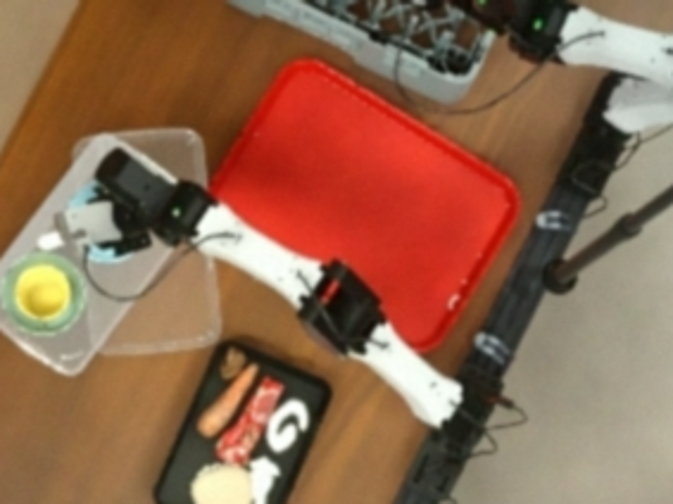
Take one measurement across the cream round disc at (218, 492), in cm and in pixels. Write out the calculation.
True size: about 8.4 cm
Edges: (195, 497), (251, 487)
Size in pixels = sqrt((251 - 195)^2 + (497 - 487)^2) = 57 px
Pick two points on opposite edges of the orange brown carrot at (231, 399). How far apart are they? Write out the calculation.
True size: about 11.4 cm
Edges: (201, 432), (254, 376)
Size in pixels = sqrt((254 - 201)^2 + (432 - 376)^2) = 77 px
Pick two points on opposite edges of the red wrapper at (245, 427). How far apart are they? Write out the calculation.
True size: about 13.1 cm
Edges: (229, 460), (269, 380)
Size in pixels = sqrt((269 - 229)^2 + (460 - 380)^2) = 89 px
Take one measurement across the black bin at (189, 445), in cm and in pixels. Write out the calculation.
True size: about 18.7 cm
Edges: (183, 418), (301, 469)
Size in pixels = sqrt((301 - 183)^2 + (469 - 418)^2) = 129 px
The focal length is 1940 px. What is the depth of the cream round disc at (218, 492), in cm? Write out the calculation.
Depth = focal length * true size / size in pixels = 1940 * 8.4 / 57 = 285.9 cm
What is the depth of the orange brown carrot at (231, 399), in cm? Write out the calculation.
Depth = focal length * true size / size in pixels = 1940 * 11.4 / 77 = 287.2 cm
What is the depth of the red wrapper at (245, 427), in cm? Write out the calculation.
Depth = focal length * true size / size in pixels = 1940 * 13.1 / 89 = 285.6 cm
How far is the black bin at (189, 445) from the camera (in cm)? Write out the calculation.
Depth = focal length * true size / size in pixels = 1940 * 18.7 / 129 = 281.2 cm
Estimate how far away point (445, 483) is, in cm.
281.3
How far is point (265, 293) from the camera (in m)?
2.854
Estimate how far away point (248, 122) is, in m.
2.851
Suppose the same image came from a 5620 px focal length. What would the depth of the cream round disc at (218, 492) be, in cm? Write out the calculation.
Depth = focal length * true size / size in pixels = 5620 * 8.4 / 57 = 828.2 cm
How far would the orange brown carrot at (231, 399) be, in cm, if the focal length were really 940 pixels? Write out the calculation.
Depth = focal length * true size / size in pixels = 940 * 11.4 / 77 = 139.2 cm
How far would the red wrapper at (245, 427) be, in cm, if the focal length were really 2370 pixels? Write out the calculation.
Depth = focal length * true size / size in pixels = 2370 * 13.1 / 89 = 348.8 cm
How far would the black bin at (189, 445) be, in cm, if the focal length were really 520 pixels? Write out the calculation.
Depth = focal length * true size / size in pixels = 520 * 18.7 / 129 = 75.4 cm
